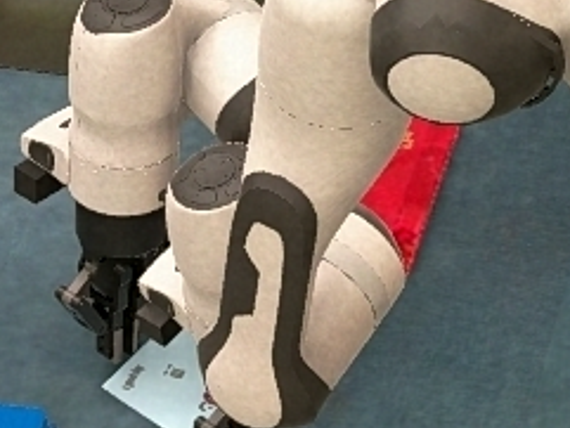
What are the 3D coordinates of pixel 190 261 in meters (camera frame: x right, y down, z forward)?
(-0.070, 0.035, 2.414)

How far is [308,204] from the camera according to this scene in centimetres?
220.3

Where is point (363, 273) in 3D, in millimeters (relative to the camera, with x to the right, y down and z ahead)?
(56, 43, 2370)

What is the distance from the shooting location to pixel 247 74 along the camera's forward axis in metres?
2.504

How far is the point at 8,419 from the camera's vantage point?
103.32 inches

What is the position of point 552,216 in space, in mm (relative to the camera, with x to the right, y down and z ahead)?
(223, 2, 2754)

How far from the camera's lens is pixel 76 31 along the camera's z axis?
2515 millimetres

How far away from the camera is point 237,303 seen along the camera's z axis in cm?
228.7

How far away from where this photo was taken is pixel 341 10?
2098 millimetres

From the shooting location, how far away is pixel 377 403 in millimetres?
2656

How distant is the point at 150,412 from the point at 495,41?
763 mm

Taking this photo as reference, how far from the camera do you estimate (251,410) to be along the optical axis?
2341 millimetres

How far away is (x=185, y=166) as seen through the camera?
2.415m
